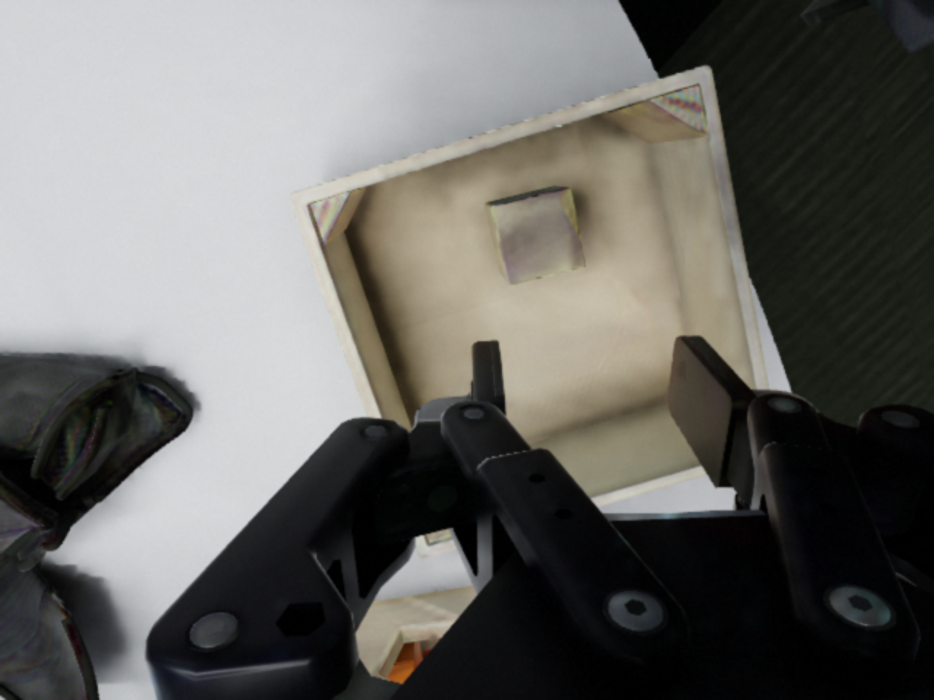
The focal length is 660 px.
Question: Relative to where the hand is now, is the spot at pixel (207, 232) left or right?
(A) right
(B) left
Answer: B

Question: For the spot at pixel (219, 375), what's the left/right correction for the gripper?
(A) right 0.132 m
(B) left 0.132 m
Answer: B

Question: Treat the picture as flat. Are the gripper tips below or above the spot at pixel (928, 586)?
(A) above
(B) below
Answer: A

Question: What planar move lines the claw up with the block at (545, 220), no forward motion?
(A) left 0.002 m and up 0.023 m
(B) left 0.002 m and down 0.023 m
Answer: A

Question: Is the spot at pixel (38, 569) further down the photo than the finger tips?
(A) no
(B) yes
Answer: B

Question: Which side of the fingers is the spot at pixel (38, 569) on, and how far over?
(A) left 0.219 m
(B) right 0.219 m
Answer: A

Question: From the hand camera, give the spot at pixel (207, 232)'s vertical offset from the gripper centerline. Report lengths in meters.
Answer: up 0.013 m

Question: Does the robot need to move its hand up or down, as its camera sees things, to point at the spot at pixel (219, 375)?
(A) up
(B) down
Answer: B

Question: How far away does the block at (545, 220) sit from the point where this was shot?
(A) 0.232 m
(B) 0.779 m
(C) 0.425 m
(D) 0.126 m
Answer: A

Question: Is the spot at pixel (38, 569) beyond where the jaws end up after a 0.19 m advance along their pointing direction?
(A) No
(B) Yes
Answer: A

